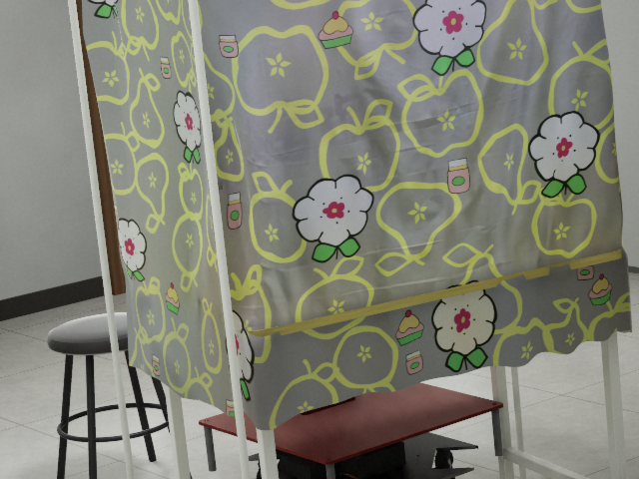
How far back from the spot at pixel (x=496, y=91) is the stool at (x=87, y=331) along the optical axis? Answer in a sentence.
Along the optical axis, the stool at (x=87, y=331) is offset behind the spot at pixel (x=496, y=91) by 1.20 m.
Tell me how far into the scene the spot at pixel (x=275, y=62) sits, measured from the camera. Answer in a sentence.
The range from the camera to the spot at pixel (x=275, y=62) is 3.95 m.
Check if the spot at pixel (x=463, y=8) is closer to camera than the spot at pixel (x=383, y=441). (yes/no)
yes
